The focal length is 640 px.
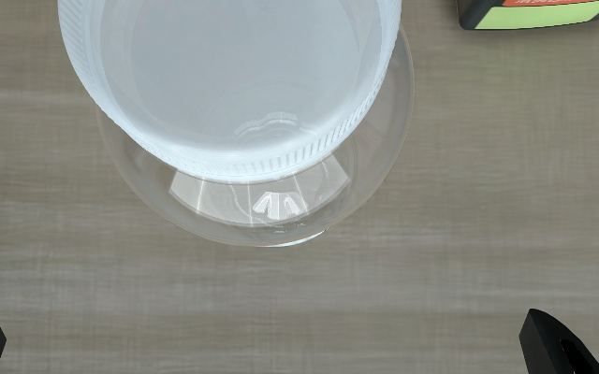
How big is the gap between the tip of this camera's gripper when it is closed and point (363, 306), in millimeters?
141

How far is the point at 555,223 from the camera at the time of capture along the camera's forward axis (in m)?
0.267

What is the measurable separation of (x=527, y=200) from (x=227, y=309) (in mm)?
132

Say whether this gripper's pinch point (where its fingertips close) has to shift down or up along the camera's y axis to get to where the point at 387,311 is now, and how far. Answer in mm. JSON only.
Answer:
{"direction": "down", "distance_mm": 22}

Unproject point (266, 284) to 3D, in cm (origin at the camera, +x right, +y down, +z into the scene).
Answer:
(-1.4, 4.0, 26.5)

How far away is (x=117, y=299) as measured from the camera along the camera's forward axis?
0.264 meters

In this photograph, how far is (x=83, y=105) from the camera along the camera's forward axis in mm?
272

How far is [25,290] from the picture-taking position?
26.4 centimetres

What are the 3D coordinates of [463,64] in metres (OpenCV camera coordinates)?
(0.070, -0.052, 0.273)

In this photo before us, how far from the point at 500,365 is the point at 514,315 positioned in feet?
0.068

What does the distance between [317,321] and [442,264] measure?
56mm

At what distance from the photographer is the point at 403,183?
0.269 m

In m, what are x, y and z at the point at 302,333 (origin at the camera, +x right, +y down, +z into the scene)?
(0.001, 0.060, 0.263)

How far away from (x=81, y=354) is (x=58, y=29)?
13.7 centimetres

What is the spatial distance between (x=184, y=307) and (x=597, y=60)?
0.202 m

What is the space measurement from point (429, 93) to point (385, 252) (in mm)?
70

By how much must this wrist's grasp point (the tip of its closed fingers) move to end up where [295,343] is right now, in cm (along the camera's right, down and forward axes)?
(0.6, 3.4, 13.4)

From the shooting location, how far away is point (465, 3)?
0.837 ft

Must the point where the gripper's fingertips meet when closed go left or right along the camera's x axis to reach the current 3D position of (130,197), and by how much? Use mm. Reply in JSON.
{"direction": "left", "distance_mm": 62}

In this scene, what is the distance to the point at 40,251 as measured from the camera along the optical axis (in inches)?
10.46

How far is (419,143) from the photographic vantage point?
0.887ft

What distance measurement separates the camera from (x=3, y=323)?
0.263 m
